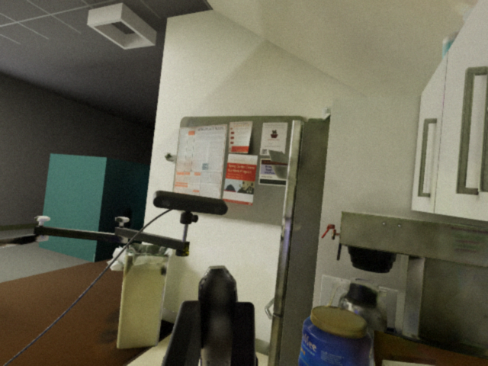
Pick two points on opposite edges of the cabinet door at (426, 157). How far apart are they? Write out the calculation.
Physical size ≈ 45.9 cm
Endpoints: (422, 211), (434, 71)
Apparent size = sqrt((434 - 422)^2 + (211 - 71)^2) = 141 px
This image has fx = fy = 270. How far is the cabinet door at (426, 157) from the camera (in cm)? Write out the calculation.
Depth = focal length * physical size / apparent size = 270 * 45.9 / 141 = 87.9 cm
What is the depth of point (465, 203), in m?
0.544
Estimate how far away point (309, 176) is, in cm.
128.5
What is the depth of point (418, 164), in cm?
101.1
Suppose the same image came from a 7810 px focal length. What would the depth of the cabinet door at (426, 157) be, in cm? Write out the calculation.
Depth = focal length * physical size / apparent size = 7810 * 45.9 / 141 = 2542.4 cm
